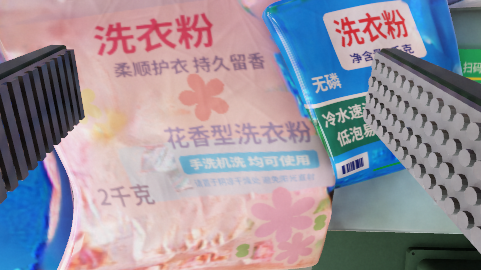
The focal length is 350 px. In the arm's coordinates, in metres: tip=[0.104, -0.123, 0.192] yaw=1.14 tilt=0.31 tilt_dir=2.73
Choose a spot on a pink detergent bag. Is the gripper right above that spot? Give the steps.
Pink detergent bag: pixel (190, 3)
Where the gripper would land: (228, 78)
Offset right in the image ≈ -0.034 m
Offset up in the image ≈ 0.064 m
Image right, in the arm's axes = (cos(yaw), sin(yaw)) = (cos(1.14), sin(1.14)) = (0.418, 0.909)
Image up, in the arm's axes = (-sin(yaw), cos(yaw)) = (-0.909, 0.418)
Move = offset right × image right + offset up × image up = -0.034 × (0.418, 0.909) + 0.064 × (-0.909, 0.418) = (-0.072, -0.004) m
New position = tip + move = (0.104, -0.123) + (-0.072, -0.004) = (0.032, -0.127) m
Length of the move = √((-0.072)² + (-0.004)²) = 0.072 m
Lined up (within 0.02 m)? 0.072 ≥ 0.02, so no
